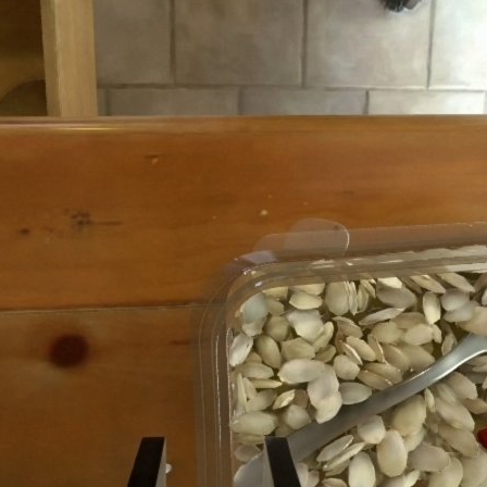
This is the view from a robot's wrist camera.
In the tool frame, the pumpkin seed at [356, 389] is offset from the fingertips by 5.8cm right, 0.1cm up and 4.8cm forward.
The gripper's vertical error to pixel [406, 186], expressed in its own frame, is 8.6cm up.
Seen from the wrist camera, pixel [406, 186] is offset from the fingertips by 8.9cm right.
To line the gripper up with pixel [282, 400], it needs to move 2.7cm right.
